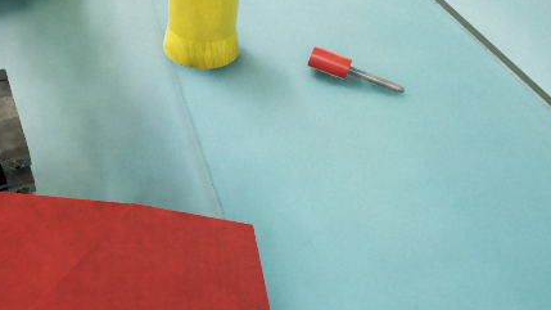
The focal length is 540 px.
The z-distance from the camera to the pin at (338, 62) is 34.8 cm.
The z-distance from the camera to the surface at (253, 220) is 26.1 cm.
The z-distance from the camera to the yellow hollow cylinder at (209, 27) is 32.8 cm.
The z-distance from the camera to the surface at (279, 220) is 26.3 cm.
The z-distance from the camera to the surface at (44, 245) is 13.3 cm.
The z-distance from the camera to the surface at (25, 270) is 12.6 cm.
